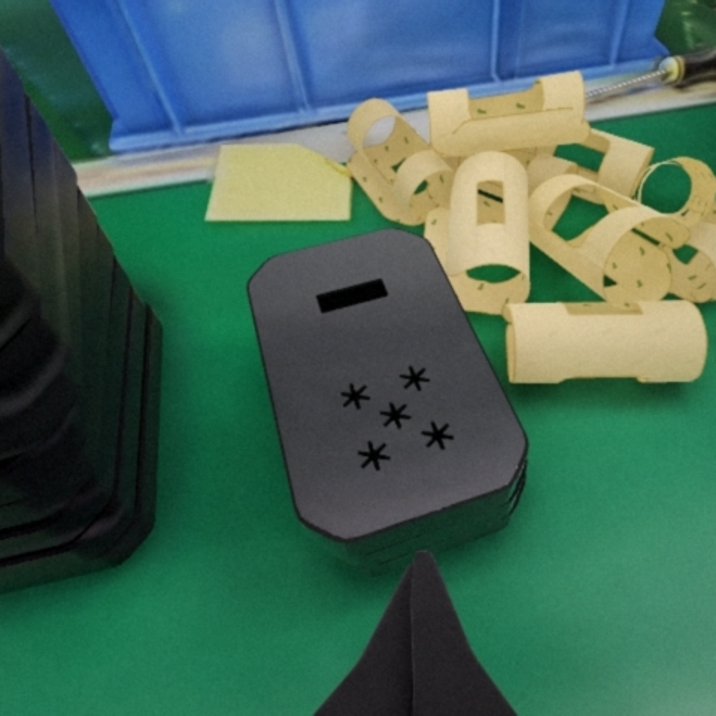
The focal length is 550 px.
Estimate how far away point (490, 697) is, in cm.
6.2
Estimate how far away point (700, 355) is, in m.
0.263
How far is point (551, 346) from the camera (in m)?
0.261
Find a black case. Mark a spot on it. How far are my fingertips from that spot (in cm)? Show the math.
Where the fingertips would meet: at (420, 580), depth ≈ 10.8 cm
Black case: at (382, 348), depth ≈ 23.8 cm
Ahead = object depth - fingertip depth = 23.8 - 10.8 = 13.0 cm
Right of the fingertips ≈ -1.7 cm
Down from the fingertips ≈ -4.8 cm
Straight-line distance = √(ahead² + right² + down²) = √(13.0² + (-1.7)² + (-4.8)²) = 14.0 cm
